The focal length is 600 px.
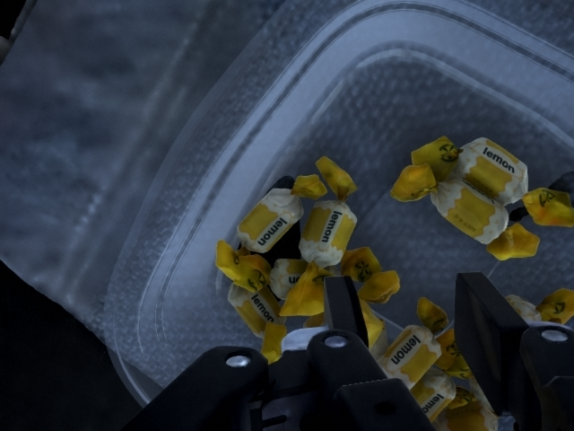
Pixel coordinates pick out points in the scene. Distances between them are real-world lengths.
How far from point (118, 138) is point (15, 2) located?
0.226 ft

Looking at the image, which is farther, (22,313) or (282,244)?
(22,313)

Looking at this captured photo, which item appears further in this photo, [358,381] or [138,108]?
[138,108]

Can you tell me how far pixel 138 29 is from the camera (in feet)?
0.753

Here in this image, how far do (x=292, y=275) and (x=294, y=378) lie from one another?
102mm

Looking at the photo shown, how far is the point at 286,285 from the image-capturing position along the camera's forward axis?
0.219m

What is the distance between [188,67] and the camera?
231 millimetres

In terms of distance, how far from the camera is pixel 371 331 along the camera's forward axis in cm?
21.1

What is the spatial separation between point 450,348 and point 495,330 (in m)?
0.090

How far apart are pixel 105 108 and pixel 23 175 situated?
0.045 m

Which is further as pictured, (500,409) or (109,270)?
(109,270)

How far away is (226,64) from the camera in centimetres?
22.8

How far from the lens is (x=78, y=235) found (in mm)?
249

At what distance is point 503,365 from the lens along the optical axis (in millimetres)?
130

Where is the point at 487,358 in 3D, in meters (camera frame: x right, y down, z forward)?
(0.047, 0.034, 0.141)

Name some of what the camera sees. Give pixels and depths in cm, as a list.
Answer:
- sweet [511,240]: 20.9 cm

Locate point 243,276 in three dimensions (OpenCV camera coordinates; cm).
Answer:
(-1.6, 2.2, 21.8)

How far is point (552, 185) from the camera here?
214mm
